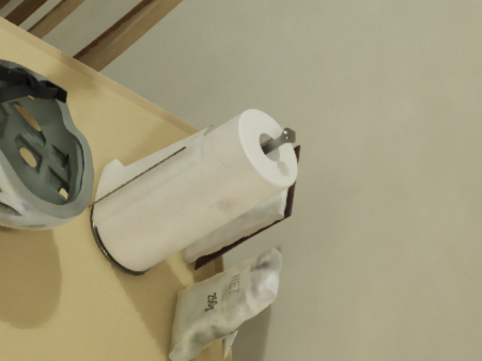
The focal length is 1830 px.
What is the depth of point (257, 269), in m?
2.527
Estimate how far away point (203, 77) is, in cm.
312.2
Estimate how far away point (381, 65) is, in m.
2.826
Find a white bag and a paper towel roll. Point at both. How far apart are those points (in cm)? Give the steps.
White bag: pixel (258, 282), depth ≈ 250.9 cm
Paper towel roll: pixel (135, 226), depth ≈ 252.6 cm
Offset in the image plane ≈ 18.6 cm
Depth offset = 252.6 - 250.9 = 1.7 cm
Distance = sqrt(offset in the image plane^2 + depth offset^2) = sqrt(18.6^2 + 1.7^2) = 18.7 cm
